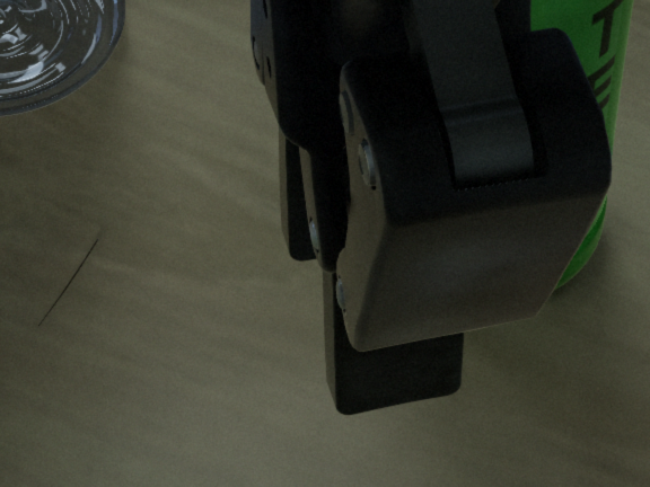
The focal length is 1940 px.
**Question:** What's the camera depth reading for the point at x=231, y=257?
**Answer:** 23.0 inches

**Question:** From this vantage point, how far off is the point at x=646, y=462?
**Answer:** 21.1 inches

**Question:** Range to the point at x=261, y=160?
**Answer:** 23.9 inches

